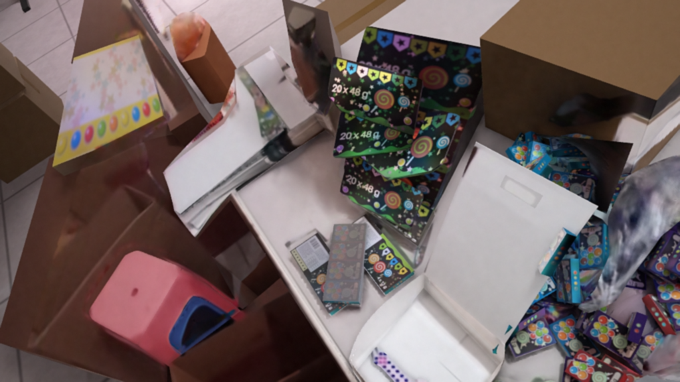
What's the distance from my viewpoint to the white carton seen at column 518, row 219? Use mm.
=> 716 mm
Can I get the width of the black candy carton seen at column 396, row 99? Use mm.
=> 119 mm
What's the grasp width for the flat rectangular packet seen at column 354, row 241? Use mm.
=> 81 mm
